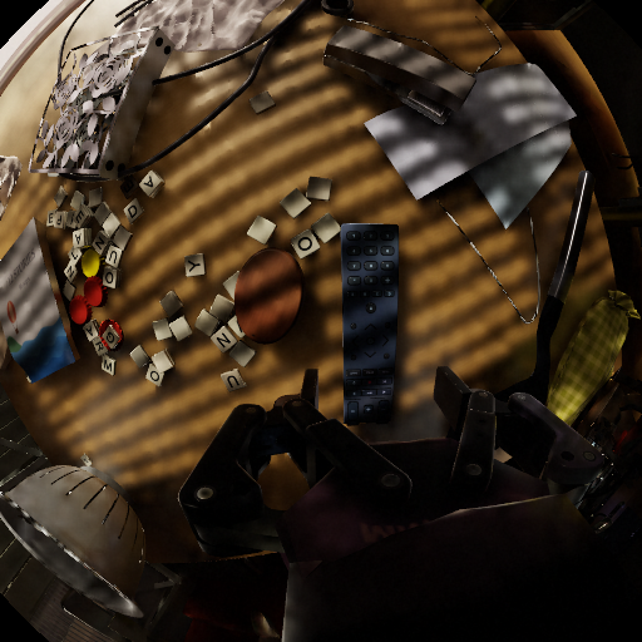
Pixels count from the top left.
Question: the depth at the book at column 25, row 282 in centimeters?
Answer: 20.9

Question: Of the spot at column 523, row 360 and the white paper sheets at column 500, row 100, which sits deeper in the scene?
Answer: spot at column 523, row 360

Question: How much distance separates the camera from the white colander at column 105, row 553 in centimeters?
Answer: 18.5

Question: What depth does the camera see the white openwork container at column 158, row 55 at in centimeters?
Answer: 15.8

